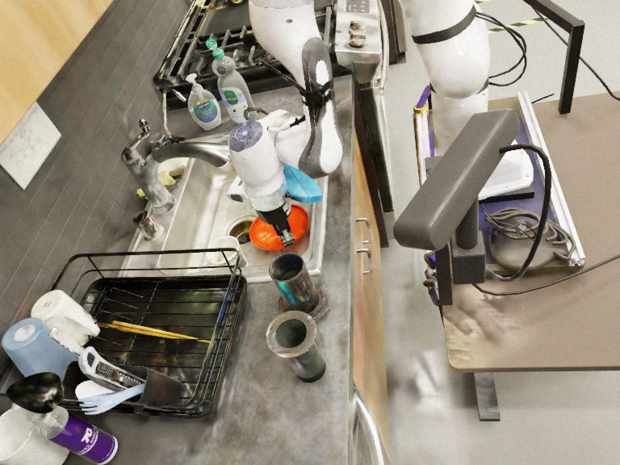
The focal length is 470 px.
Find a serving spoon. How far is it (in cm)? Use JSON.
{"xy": [39, 393], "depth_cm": 69.9}
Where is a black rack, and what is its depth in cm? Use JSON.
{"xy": [215, 395], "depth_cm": 78.4}
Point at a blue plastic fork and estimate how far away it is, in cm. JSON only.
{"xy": [103, 400], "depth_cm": 69.2}
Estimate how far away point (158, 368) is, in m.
0.889
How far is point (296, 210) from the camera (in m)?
1.234
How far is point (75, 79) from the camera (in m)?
1.140
